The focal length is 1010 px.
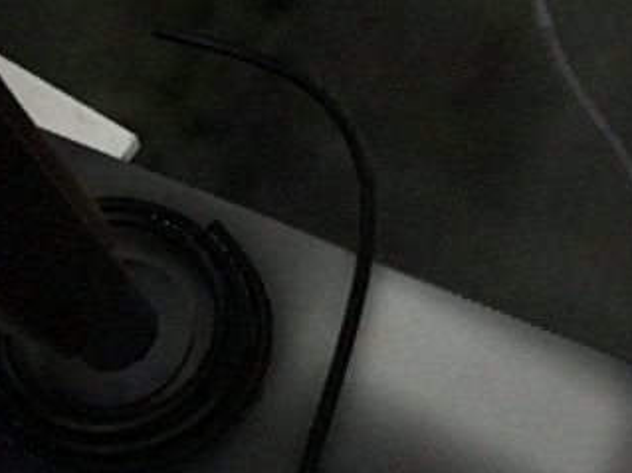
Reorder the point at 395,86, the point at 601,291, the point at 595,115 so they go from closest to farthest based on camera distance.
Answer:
the point at 595,115 < the point at 601,291 < the point at 395,86

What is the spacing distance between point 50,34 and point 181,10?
6.31 inches

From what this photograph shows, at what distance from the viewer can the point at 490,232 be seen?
1.139m

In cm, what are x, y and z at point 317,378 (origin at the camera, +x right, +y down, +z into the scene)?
(0.1, 4.4, 31.4)

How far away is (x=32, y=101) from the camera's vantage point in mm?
1190

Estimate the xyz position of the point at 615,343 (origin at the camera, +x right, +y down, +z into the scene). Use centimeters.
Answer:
(32.8, 11.8, 108.4)

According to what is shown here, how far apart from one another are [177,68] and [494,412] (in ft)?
3.252

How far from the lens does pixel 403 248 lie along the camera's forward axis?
1137 millimetres

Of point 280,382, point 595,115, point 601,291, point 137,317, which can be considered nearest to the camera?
point 137,317

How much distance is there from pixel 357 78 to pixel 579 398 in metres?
0.947

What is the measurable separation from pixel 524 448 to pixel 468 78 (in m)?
0.955

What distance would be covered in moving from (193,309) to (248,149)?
0.877 meters

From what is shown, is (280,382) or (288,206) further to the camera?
(288,206)

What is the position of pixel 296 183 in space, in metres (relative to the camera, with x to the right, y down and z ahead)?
(-0.022, -0.062, 1.174)

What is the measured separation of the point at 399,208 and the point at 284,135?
0.539ft

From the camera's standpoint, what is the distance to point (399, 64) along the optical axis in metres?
1.224

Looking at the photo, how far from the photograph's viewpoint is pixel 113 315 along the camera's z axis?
0.278m

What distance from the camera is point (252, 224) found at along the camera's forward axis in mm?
335

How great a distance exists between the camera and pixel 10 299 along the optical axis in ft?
0.650

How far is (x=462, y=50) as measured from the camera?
1.227 m

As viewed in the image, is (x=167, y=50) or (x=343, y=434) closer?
(x=343, y=434)

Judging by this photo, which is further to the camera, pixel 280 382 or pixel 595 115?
pixel 595 115

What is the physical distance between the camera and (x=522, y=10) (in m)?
1.244
